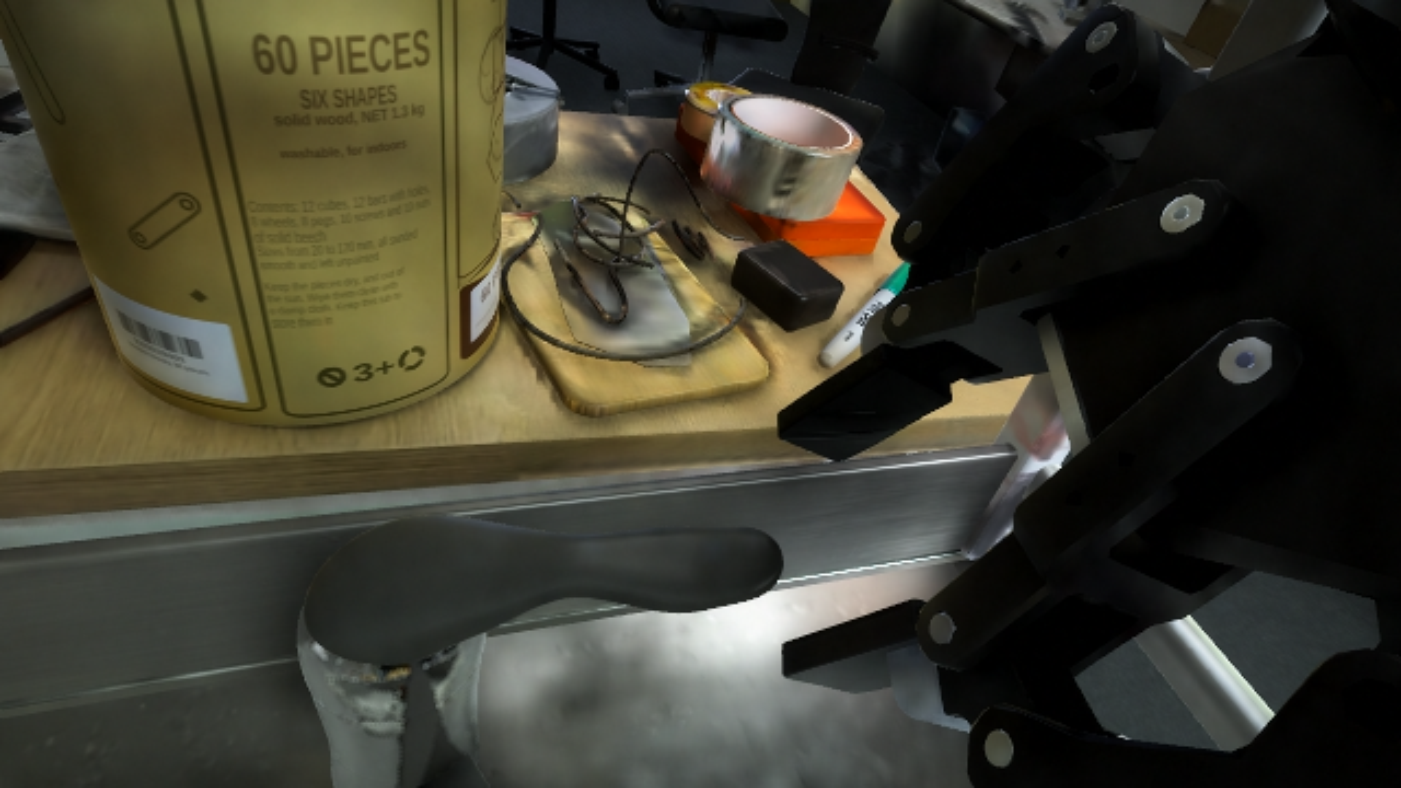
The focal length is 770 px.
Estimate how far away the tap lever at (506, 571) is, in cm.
18.4
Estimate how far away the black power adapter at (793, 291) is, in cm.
48.1
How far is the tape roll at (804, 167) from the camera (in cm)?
52.1
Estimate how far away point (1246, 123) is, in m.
0.111
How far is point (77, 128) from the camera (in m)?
0.257
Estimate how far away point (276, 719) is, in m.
0.257
